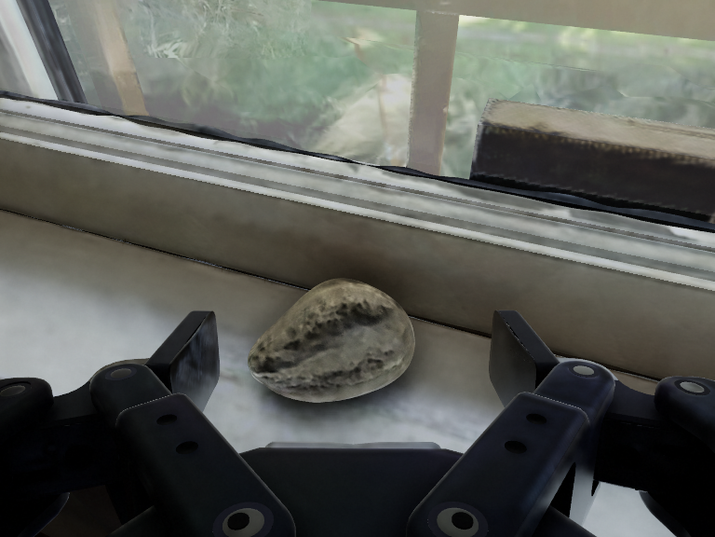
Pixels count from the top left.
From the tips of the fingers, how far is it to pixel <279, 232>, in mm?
roughly 67 mm

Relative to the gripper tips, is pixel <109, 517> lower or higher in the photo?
lower

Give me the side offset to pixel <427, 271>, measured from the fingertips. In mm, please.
right 28 mm

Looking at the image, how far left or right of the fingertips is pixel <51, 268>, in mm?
left 138 mm

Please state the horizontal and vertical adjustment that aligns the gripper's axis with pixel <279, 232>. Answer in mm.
left 31 mm, up 19 mm

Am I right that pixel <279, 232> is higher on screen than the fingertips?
yes

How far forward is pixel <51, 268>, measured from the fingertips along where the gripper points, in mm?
roughly 75 mm

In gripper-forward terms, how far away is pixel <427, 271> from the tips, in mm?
roughly 39 mm

